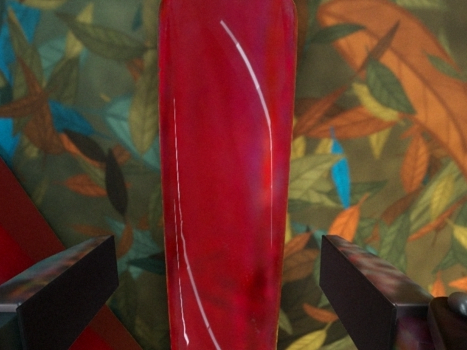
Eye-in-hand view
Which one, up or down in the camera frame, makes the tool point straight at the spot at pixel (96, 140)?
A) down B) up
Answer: B) up
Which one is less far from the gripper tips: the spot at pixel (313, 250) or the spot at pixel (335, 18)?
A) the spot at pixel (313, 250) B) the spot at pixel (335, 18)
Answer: A) the spot at pixel (313, 250)
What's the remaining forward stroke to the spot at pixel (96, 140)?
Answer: 0.026 m.
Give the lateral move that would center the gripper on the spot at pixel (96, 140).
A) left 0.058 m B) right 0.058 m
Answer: A) left 0.058 m
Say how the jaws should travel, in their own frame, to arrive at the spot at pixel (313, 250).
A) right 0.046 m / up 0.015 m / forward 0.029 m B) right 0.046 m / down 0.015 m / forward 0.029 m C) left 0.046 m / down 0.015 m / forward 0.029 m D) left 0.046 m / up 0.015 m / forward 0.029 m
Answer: B) right 0.046 m / down 0.015 m / forward 0.029 m
